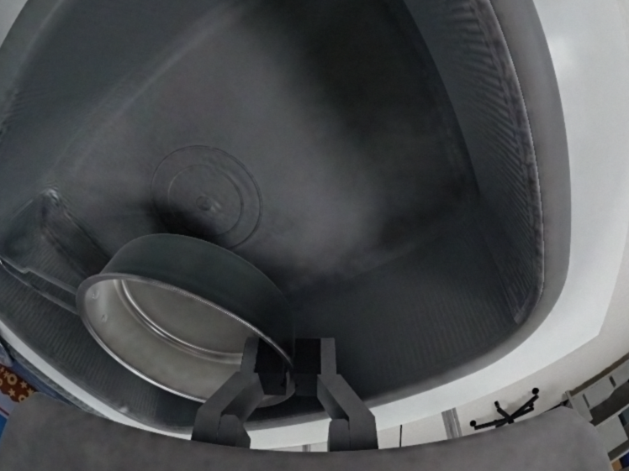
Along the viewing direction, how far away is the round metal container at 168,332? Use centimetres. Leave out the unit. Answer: 14.5
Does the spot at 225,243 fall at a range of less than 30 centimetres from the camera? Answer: yes
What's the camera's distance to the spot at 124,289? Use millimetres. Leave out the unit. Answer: 125
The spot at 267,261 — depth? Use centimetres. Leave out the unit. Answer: 15.7
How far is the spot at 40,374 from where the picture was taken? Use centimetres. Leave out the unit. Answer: 13.5
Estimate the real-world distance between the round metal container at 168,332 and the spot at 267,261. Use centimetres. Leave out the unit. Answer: 6.8
